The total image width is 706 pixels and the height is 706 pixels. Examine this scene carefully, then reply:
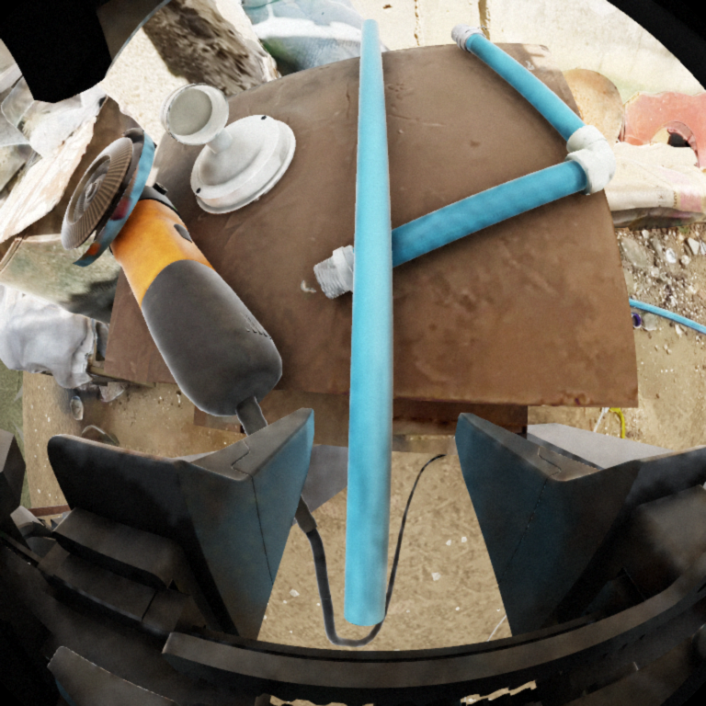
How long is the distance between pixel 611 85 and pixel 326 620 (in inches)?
46.11

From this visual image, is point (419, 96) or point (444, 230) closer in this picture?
point (444, 230)

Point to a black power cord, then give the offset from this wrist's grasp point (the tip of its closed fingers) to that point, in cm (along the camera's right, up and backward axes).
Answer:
(319,546), offset (-3.1, -8.8, -6.2)

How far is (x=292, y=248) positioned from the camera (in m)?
0.23

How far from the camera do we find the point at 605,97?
52.8cm

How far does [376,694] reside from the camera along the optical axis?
0.068 feet

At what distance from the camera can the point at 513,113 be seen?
19.5 cm

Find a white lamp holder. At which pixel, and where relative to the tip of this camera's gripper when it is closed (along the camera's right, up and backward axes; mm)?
[230, 154], offset (-114, 191, -122)

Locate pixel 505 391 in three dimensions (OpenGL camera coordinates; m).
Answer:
(0.088, -0.022, -0.178)

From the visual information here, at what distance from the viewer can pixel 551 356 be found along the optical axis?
172 mm

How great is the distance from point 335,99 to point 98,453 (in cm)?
32.9

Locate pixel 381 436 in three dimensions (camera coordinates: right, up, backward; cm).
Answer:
(1.2, -3.7, -14.3)

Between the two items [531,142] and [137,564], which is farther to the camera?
[531,142]

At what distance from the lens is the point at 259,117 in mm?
245

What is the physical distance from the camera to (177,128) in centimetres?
21.1

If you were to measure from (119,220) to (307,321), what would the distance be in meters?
0.17

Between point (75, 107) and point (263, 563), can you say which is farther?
point (75, 107)

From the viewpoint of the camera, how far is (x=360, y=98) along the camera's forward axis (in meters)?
0.20

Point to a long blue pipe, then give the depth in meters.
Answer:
(364, 494), 0.136 meters

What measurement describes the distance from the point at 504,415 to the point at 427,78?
12.38 inches
